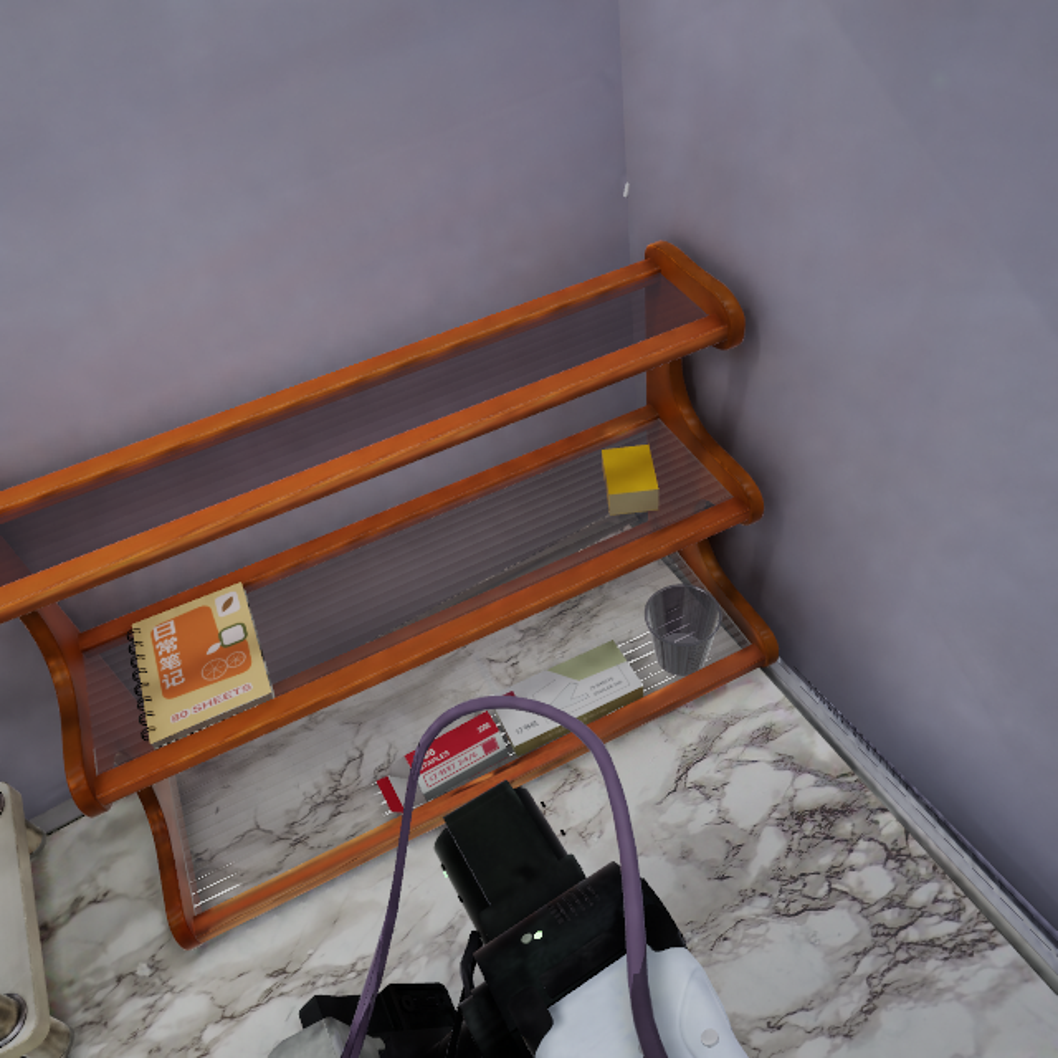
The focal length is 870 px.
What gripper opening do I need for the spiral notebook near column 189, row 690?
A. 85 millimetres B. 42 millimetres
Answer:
A
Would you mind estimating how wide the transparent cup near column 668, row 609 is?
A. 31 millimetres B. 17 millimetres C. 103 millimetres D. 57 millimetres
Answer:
D
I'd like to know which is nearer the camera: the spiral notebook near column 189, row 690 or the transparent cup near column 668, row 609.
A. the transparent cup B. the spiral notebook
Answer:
B
